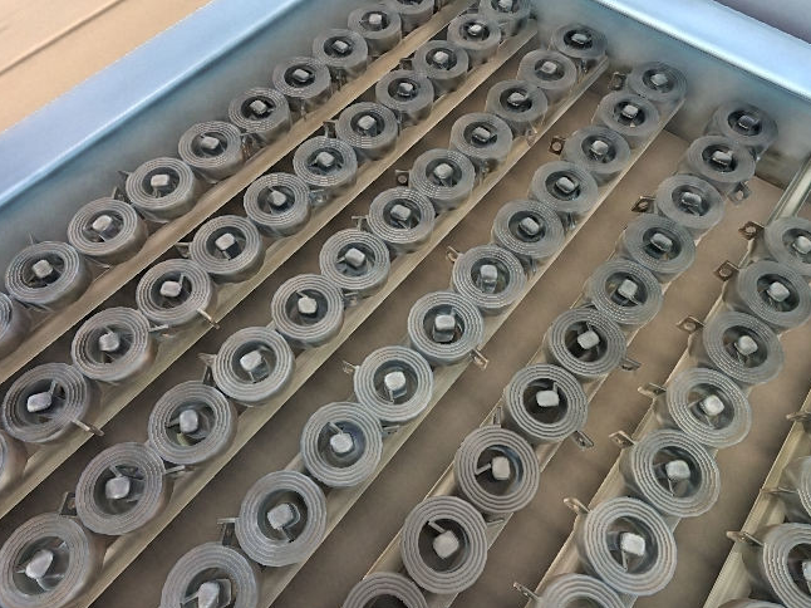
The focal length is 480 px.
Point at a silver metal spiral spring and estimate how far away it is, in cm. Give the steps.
Location: (407, 403)
Endpoints: (380, 348), (406, 424)
Span in the image = sqrt((406 - 380)^2 + (424 - 348)^2) = 80 px
Real span ≈ 2.2 cm
Distance = focal length * real span / span in the image = 480 * 2.2 / 80 = 13.2 cm
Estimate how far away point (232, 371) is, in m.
0.131
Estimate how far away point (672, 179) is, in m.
0.160
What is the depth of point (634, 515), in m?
0.116
